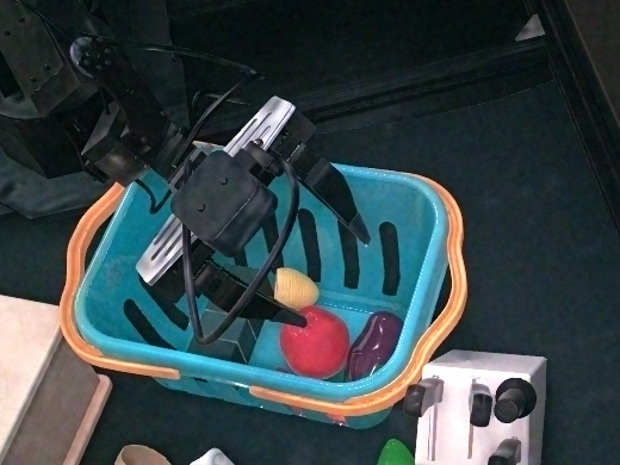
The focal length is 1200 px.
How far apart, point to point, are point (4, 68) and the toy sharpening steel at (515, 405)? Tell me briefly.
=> ~52.5 centimeters
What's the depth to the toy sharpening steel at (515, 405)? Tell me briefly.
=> 68.0 centimeters from the camera.
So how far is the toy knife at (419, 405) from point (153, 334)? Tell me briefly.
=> Estimated: 32.9 centimeters.
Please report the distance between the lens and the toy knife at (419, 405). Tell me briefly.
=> 69.2 centimeters or so.
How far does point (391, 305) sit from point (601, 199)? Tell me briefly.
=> Approximately 19.2 centimeters.
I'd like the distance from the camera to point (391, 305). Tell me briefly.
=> Point (391, 305) sits about 93.1 centimeters away.
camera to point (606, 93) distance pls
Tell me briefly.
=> 96.8 centimeters or so.
